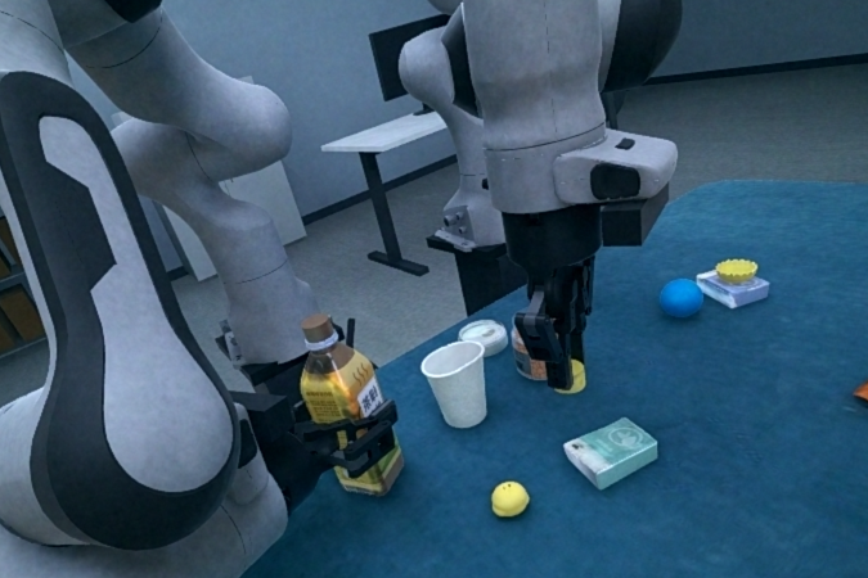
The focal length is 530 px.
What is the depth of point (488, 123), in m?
0.38
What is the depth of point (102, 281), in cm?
25.8
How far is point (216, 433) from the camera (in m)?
0.27
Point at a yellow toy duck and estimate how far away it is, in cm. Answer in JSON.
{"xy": [508, 496], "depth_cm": 48.4}
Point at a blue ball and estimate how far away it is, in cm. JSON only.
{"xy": [683, 299], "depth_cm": 67.5}
